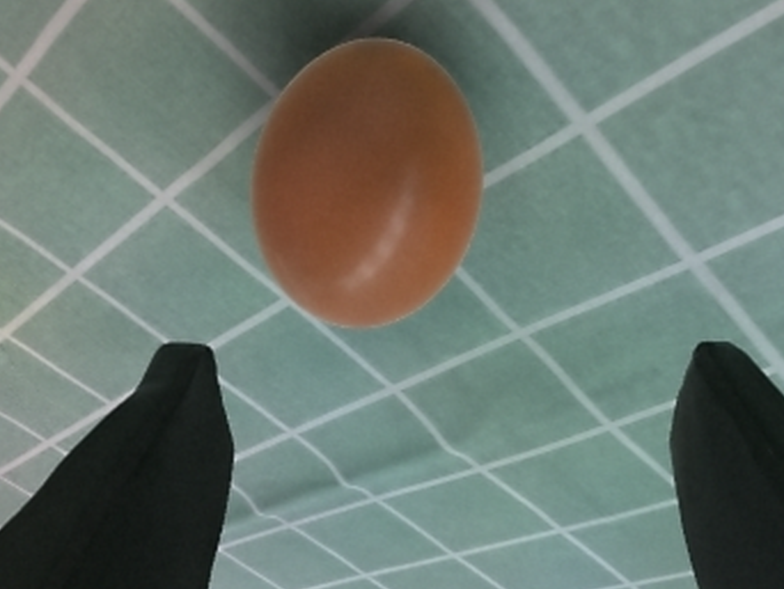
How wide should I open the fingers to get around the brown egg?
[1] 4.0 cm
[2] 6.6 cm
1
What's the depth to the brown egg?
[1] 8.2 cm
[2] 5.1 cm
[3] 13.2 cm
3
